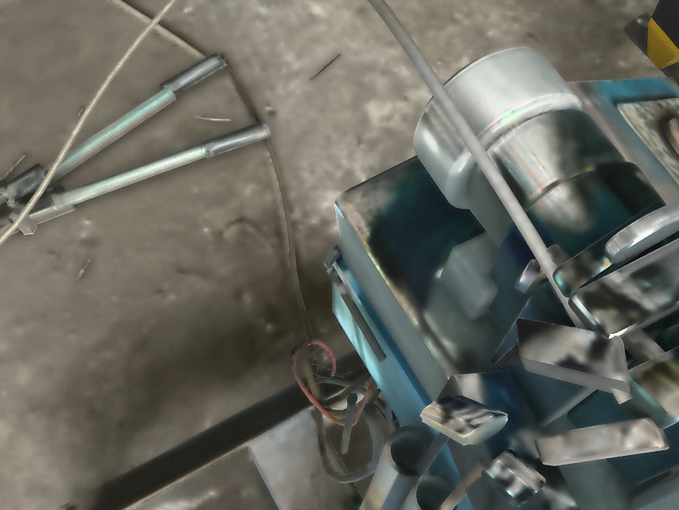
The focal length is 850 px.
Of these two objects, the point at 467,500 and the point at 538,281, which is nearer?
the point at 538,281

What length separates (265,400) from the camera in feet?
4.05

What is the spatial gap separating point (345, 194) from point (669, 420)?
236mm

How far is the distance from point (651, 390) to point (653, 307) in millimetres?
31

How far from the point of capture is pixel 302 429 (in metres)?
1.14

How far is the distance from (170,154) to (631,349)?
124.3 centimetres

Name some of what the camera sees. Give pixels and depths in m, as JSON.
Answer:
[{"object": "cable", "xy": [372, 408], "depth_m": 0.617}, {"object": "bolt cutter", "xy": [60, 197], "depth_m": 1.442}]

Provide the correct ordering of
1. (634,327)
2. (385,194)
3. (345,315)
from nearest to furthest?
(634,327)
(385,194)
(345,315)

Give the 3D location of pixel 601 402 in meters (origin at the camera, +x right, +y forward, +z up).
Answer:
(0.121, 0.390, -0.068)

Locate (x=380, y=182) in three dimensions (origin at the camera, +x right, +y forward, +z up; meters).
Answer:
(0.023, 0.490, 0.042)

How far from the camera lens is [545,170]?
1.204 ft

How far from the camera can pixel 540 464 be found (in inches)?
15.52

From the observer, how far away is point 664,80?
1.957 feet

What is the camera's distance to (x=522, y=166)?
370 mm

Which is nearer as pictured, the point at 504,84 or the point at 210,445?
the point at 504,84

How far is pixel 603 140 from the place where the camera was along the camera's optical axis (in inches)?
15.18

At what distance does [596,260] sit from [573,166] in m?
0.06

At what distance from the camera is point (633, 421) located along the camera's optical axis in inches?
12.50
